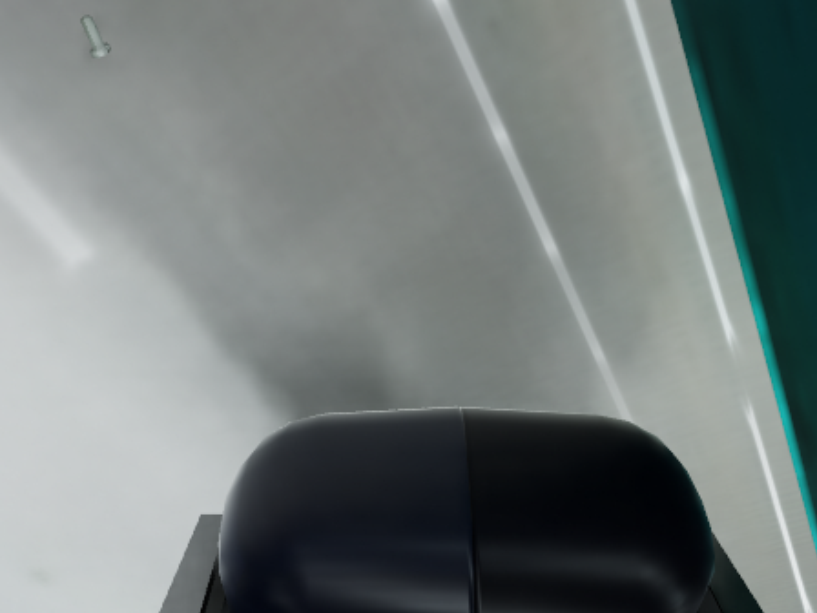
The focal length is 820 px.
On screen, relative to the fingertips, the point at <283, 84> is higher.
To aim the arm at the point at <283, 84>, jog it 0.025 m left and 0.069 m up.
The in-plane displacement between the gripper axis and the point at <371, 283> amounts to 0.013 m left and 0.032 m up.
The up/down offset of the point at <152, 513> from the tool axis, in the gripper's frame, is 0.034 m down.
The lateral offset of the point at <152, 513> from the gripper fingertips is 0.063 m left.
